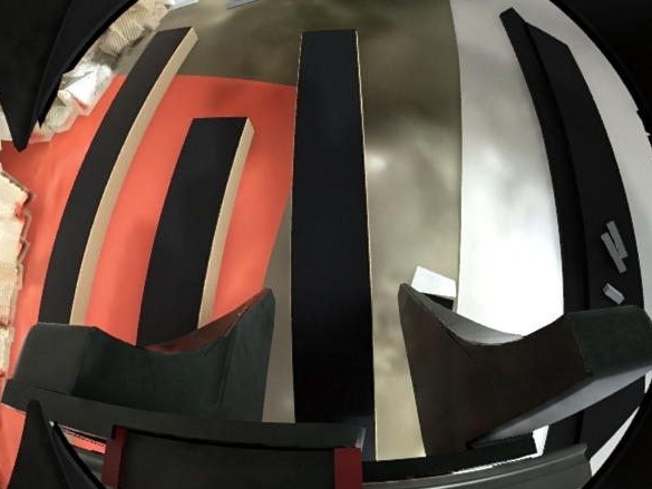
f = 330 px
> How far off is the black edging strip located at (576, 137) from the hand's fingertips?
0.197 m.
> How far away from the fingertips is the spot at (146, 28)?
0.316 m.
> Before grasping the spot at (100, 64), should you move the gripper right?
No.
> What is the remaining forward travel for the fingers to reach the spot at (100, 64)?
0.189 m.
